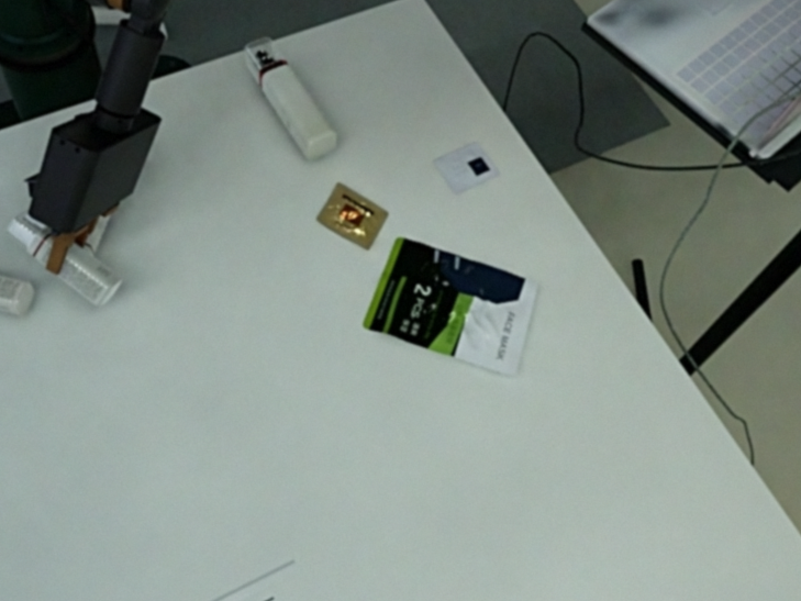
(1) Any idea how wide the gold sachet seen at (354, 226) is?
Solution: Width-wise, the gold sachet seen at (354, 226) comes in at 0.069 meters.
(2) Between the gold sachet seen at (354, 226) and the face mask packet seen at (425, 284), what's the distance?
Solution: From the gold sachet seen at (354, 226) to the face mask packet seen at (425, 284) it is 0.102 meters.
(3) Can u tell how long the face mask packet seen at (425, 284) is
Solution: The actual length of the face mask packet seen at (425, 284) is close to 0.164 meters.
